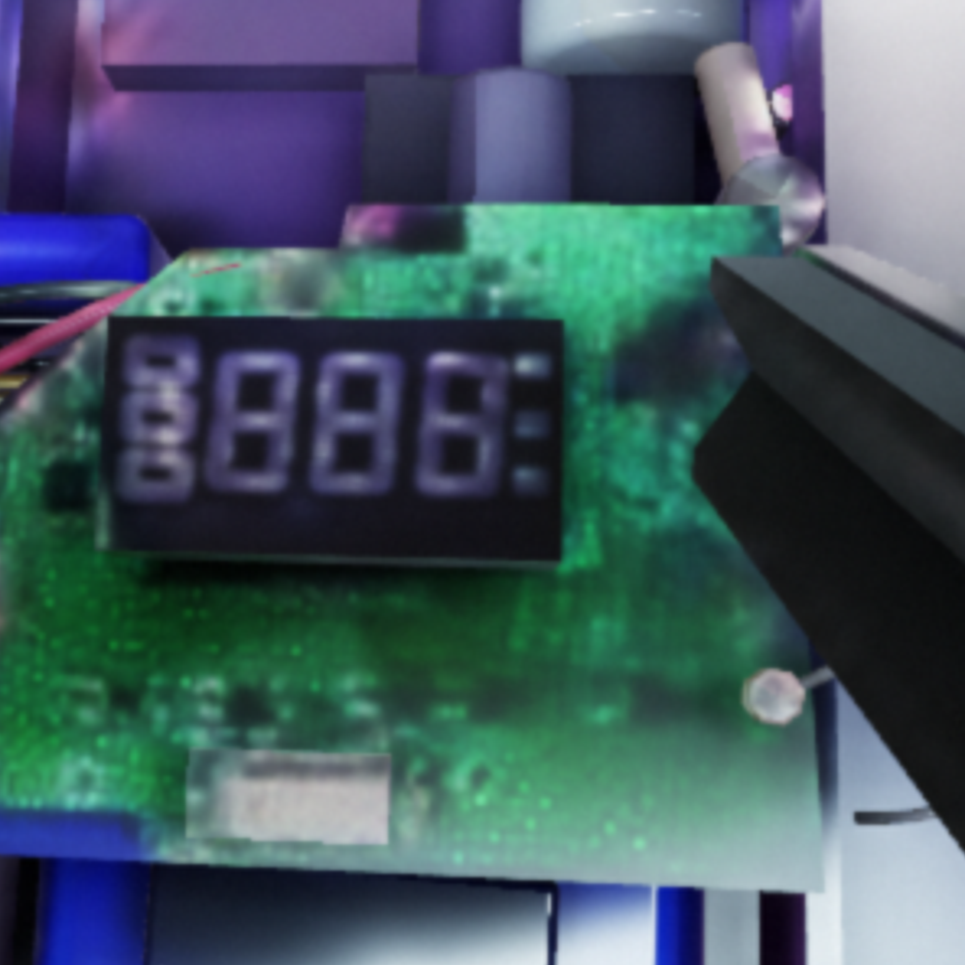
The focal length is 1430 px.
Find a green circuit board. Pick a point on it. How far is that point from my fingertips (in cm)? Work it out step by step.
Where the fingertips would meet: at (332, 346), depth ~ 13.2 cm
Green circuit board: at (435, 604), depth ~ 14.5 cm
Ahead = object depth - fingertip depth = 14.5 - 13.2 = 1.3 cm
Right of the fingertips ~ 1.1 cm
Down from the fingertips ~ 2.5 cm
Total distance = sqrt(ahead**2 + right**2 + down**2) = sqrt(1.3**2 + 1.1**2 + 2.5**2) = 3.0 cm
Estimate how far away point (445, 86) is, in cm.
17.7
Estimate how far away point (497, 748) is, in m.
0.14
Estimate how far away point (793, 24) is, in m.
0.17
